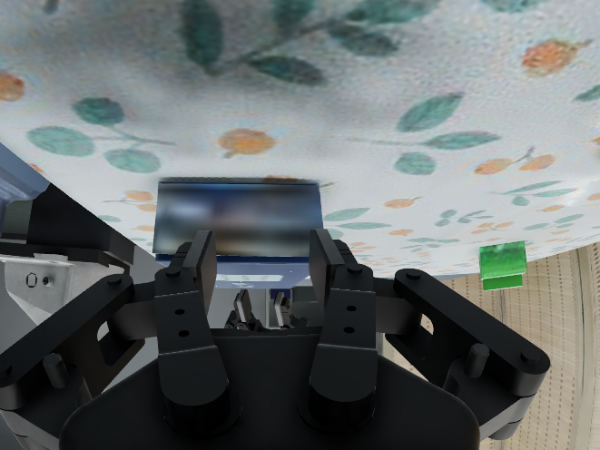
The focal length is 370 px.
**Question:** If the end effector travels 50 centimetres straight along where it's pointed, does it stop short of the green toy building block located at (x=506, y=268)? Return a boolean.
**Answer:** False

**Question:** If the end effector travels 8 centimetres straight along where it's pointed, does it stop short of point (x=122, y=216)? Return a boolean.
**Answer:** True

**Question:** If the end effector travels 9 centimetres straight along where it's pointed, does it stop short of point (x=494, y=232)? Return a boolean.
**Answer:** True

**Question:** If the end effector travels 40 centimetres straight along where it's pointed, does it stop short of point (x=73, y=255)? Return a boolean.
**Answer:** False

**Question:** Distance and direction, both horizontal and vertical, from the gripper's aim to the green toy building block located at (x=506, y=268)?
**Answer:** Right 31.7 centimetres; down 13.2 centimetres.

**Question:** Estimate how far point (x=73, y=255) sits to the left or right of the gripper tips.
**Answer:** Left 26.1 centimetres.

